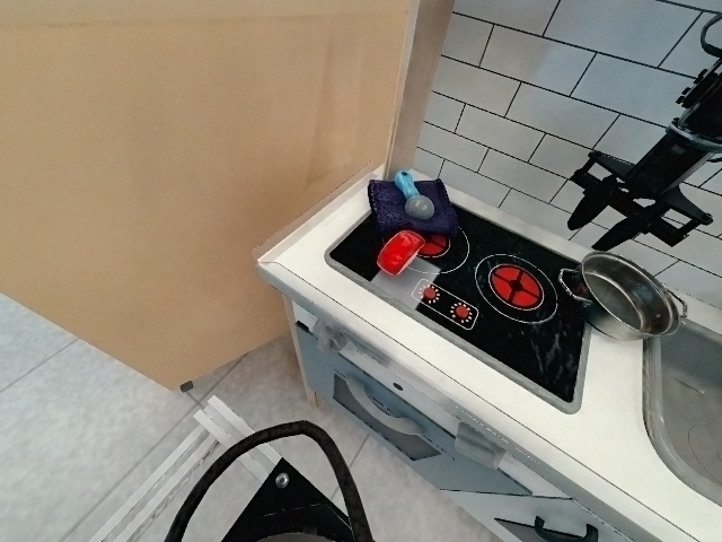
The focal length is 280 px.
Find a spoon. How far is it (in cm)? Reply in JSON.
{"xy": [425, 206], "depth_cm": 33.9}
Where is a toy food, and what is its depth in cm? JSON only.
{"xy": [410, 241], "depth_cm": 29.4}
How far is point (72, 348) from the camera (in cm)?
87.4
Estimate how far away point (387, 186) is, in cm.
37.7
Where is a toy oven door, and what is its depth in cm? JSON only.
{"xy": [401, 421], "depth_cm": 35.7}
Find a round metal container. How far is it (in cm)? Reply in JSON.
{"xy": [627, 312], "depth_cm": 30.6}
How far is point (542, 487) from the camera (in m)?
0.27
